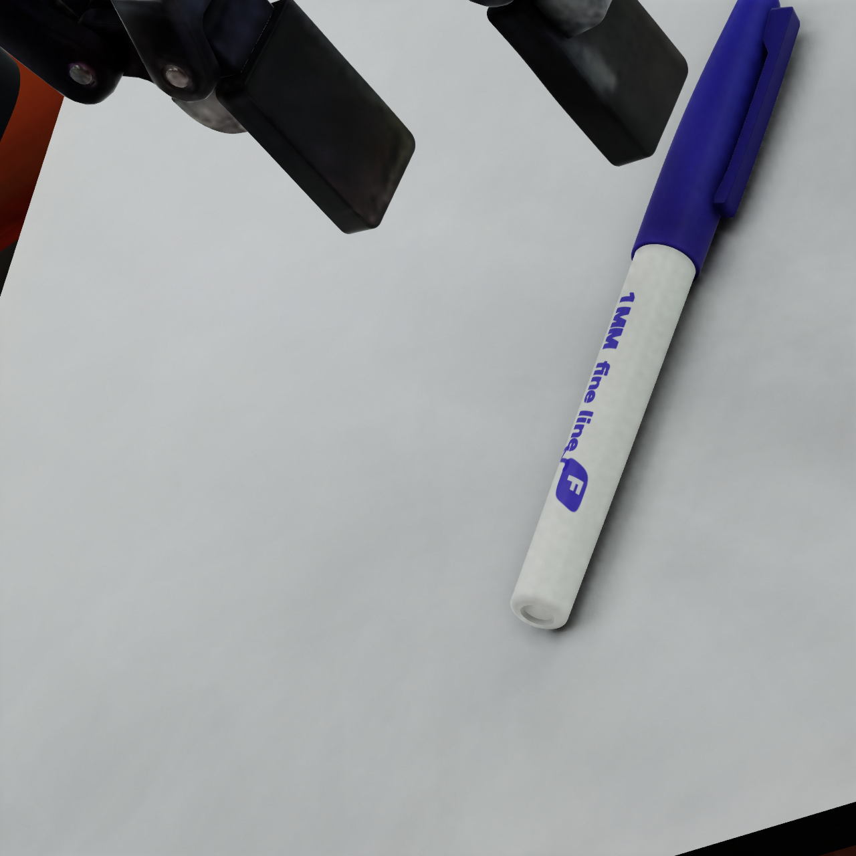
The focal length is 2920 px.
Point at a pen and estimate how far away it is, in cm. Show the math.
Position in the image: (562, 569)
Edges: (572, 426), (631, 447)
Size in pixels = √((631 - 572)² + (447 - 426)²) = 63 px
Real size ≈ 1.0 cm
Depth = focal length × real size / size in pixels = 2920 × 1.0 / 63 = 46.3 cm
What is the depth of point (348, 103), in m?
0.499
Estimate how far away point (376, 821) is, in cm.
47.9
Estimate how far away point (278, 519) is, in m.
0.556
